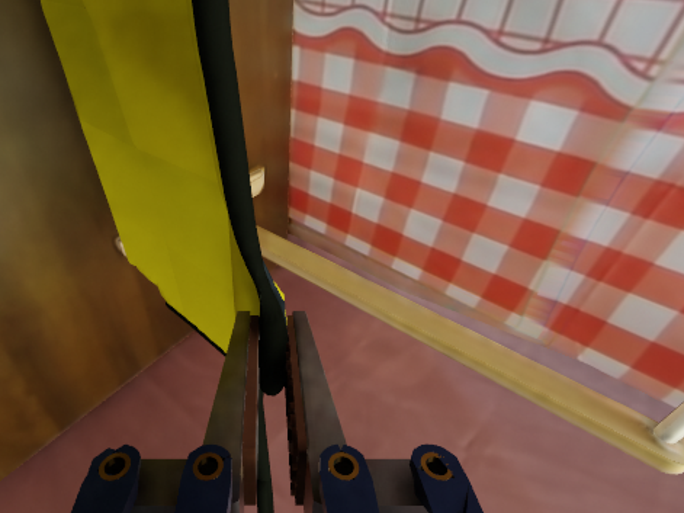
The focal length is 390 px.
As for the surface at (77, 89) and the surface at (189, 317), the farther away is the surface at (189, 317).
The distance of the surface at (234, 150) from the surface at (164, 333) is about 18.4 inches.
By my estimate, the surface at (234, 150) is 3.7 inches from the camera.
The surface at (189, 317) and the surface at (23, 417) sit about 10.0 inches from each other.
